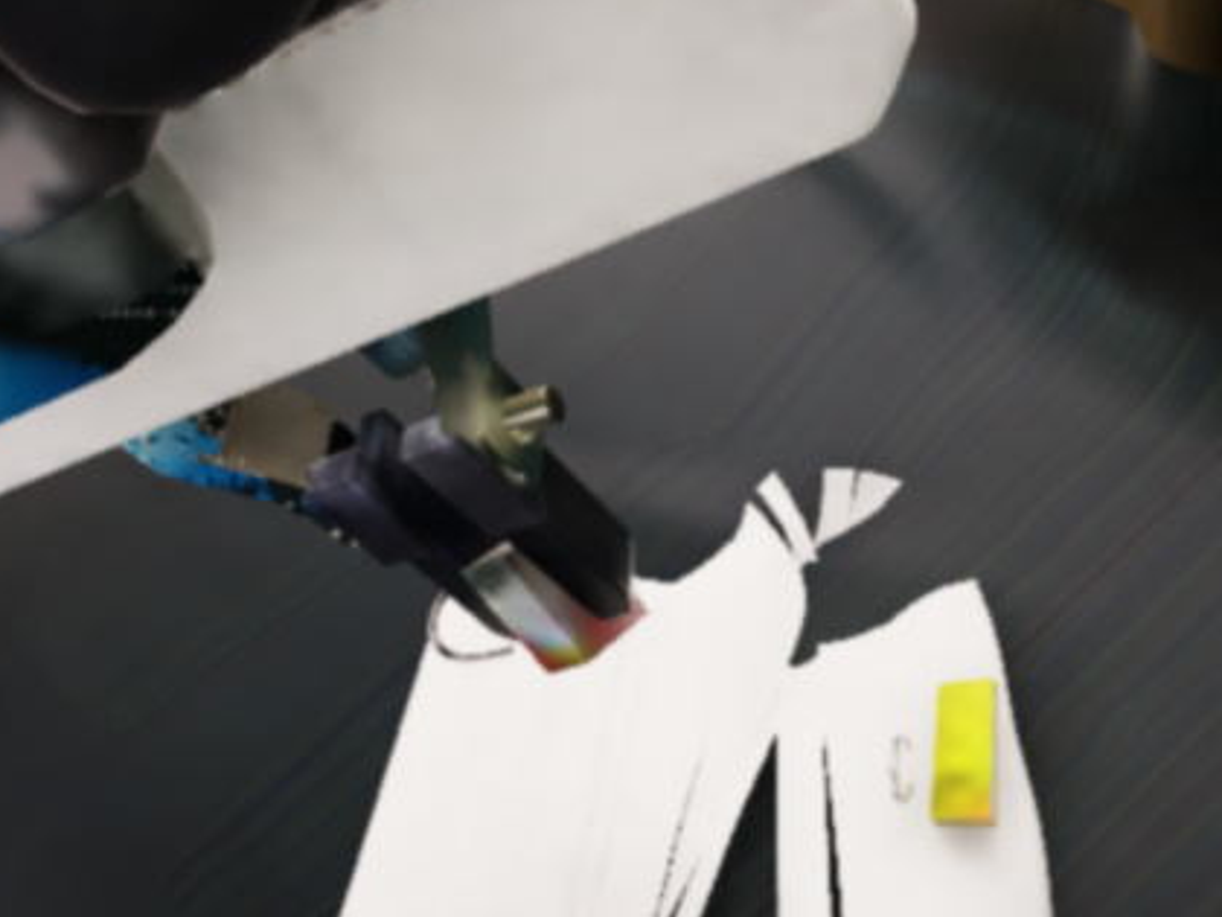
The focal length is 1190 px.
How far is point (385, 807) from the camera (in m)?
0.30
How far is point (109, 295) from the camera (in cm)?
9.4
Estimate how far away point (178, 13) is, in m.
0.06
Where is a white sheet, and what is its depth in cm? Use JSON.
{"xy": [490, 749], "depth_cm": 30.1}
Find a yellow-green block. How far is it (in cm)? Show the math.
Position in the image: (961, 784)
Edge pixels: (964, 681), (964, 826)
Apparent size = 826 − 681 = 145 px
Actual size ≈ 3.1 cm
Distance = focal length × actual size / apparent size = 1190 × 3.1 / 145 = 25.4 cm
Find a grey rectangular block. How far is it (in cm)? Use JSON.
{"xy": [551, 609], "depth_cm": 21.5}
